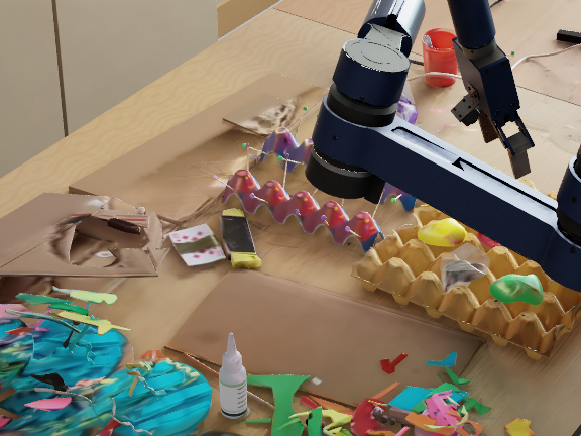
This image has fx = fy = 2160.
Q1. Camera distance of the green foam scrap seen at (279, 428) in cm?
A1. 261

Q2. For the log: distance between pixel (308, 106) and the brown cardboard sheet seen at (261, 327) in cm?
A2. 51

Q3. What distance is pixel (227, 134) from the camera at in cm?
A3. 311

